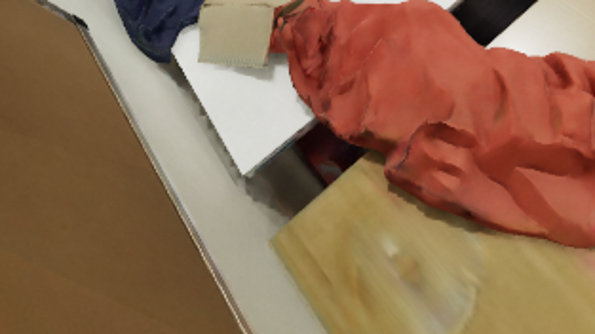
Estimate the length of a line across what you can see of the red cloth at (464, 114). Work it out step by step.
Real size ≈ 20.7 cm
Endpoints: (436, 208), (485, 47)
Apparent size = √((485 − 436)² + (208 − 47)²) = 168 px
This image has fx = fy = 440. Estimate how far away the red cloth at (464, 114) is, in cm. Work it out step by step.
Depth = focal length × real size ÷ apparent size = 440 × 20.7 ÷ 168 = 54.2 cm
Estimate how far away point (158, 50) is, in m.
0.81
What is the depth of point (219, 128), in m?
0.72
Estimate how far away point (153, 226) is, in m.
0.41
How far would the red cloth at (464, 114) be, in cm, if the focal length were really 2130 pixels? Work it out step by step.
Depth = focal length × real size ÷ apparent size = 2130 × 20.7 ÷ 168 = 262.4 cm
